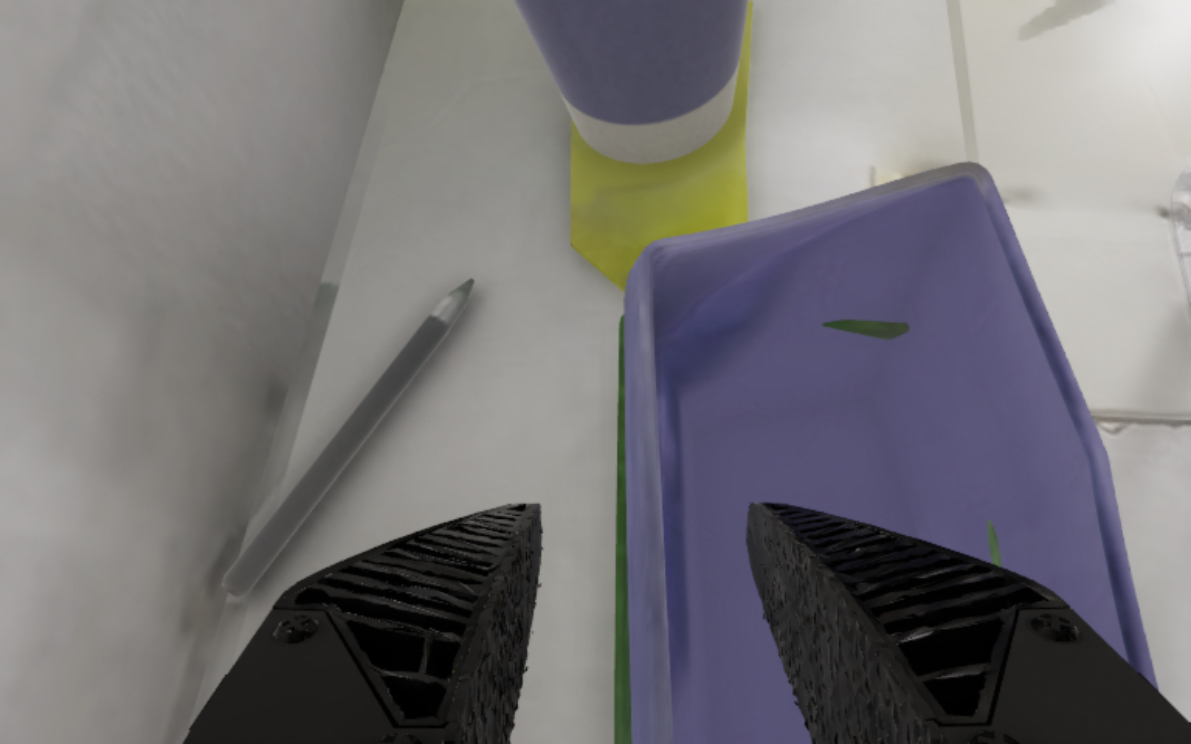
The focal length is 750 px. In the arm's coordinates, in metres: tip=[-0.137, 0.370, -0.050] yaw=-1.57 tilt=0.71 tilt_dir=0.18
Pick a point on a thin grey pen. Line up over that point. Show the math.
Thin grey pen: at (453, 307)
Spot straight below the gripper: (647, 531)
Error right in the image: about -0.073 m
Error up in the image: about 0.099 m
Image right, in the arm's axes = (cos(yaw), sin(yaw)) = (cos(-1.57), sin(-1.57)) = (0.001, -1.000)
Image up, in the arm's axes = (-sin(yaw), cos(yaw)) = (1.000, 0.001)
Move = error right * image right + error up * image up = -0.073 * (0.001, -1.000) + 0.099 * (1.000, 0.001) = (0.099, 0.073) m
Target = tip + move = (-0.137, 0.370) + (0.099, 0.073) = (-0.038, 0.443) m
Length of the move = sqrt(0.099^2 + 0.073^2) = 0.123 m
Lined up already (within 0.02 m)? 0.123 >= 0.02, so no
